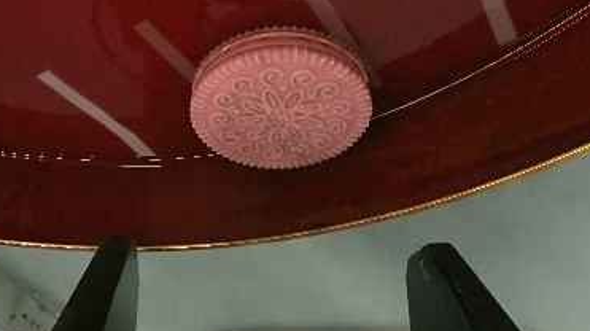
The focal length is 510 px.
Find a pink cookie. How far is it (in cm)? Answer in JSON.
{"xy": [239, 99], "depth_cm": 12.2}
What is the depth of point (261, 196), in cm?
14.7
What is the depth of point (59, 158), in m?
0.159
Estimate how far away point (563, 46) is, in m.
0.113
